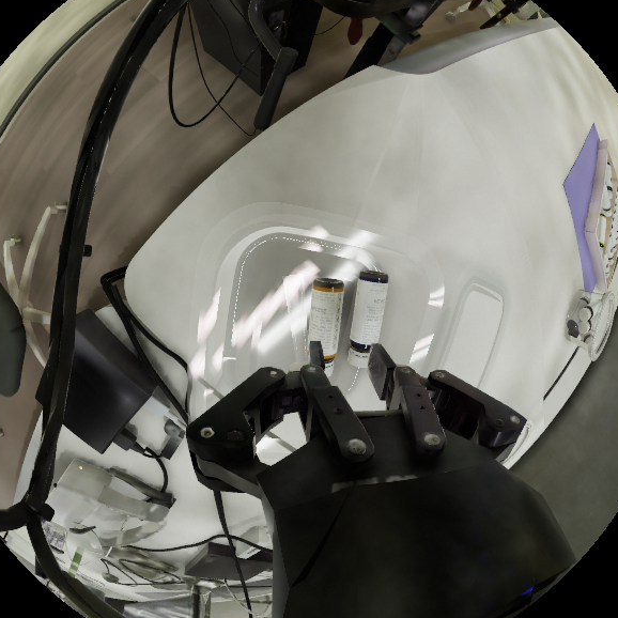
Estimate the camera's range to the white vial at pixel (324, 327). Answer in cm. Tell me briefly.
19.3 cm or so.

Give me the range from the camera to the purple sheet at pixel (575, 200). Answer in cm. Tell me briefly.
The depth is 24.2 cm.

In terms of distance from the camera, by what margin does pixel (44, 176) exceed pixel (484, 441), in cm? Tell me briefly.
About 52.4 cm further away.

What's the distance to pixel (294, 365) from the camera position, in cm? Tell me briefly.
The camera is 13.9 cm from pixel (294, 365).

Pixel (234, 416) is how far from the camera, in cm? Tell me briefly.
About 8.5 cm.

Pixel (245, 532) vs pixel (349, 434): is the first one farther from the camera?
yes

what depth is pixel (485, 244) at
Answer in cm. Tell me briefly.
It's about 22.9 cm away.

